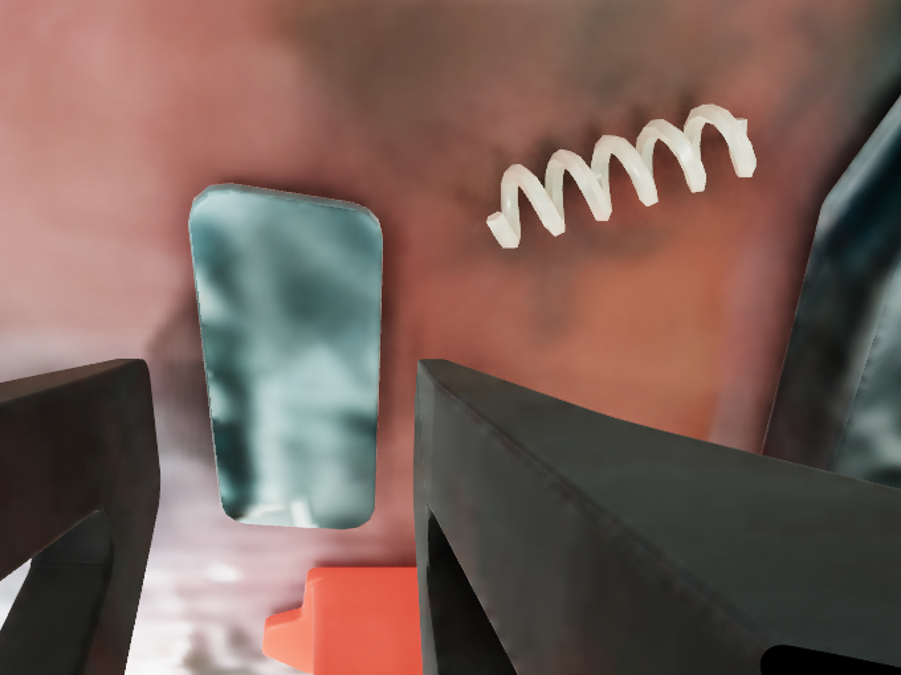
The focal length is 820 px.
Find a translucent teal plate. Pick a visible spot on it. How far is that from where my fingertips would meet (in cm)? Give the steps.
Where the fingertips would meet: pixel (285, 425), depth: about 7.5 cm
Translucent teal plate: pixel (313, 369), depth: about 7.5 cm
Ahead = object depth - fingertip depth = 7.5 - 7.5 = 0.0 cm
Right of the fingertips: about 0.3 cm
Down from the fingertips: about -0.5 cm
Total distance = sqrt(ahead^2 + right^2 + down^2) = sqrt(0.0^2 + 0.3^2 + (-0.5)^2) = 0.6 cm
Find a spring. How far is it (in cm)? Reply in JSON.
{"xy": [743, 158], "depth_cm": 6.2}
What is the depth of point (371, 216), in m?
0.068
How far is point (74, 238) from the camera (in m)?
0.069
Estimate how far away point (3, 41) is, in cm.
6.0
